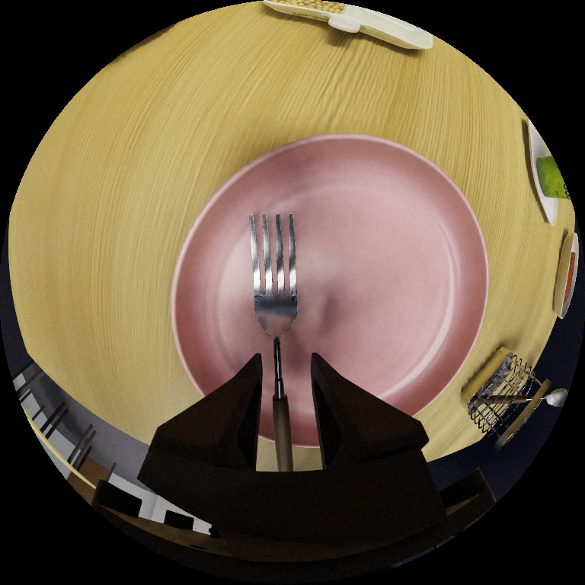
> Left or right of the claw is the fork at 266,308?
I'd say left.
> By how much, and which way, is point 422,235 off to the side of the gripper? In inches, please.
Best guess: 3.5 in to the right.
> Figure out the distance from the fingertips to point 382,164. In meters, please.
Looks like 0.124 m.
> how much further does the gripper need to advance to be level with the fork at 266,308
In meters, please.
0.013 m in the pointing direction.
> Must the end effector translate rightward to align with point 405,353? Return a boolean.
True
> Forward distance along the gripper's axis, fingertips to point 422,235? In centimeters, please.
Still 2.4 cm.
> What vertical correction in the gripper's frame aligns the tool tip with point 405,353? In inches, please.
It's 0.7 in down in the gripper's frame.
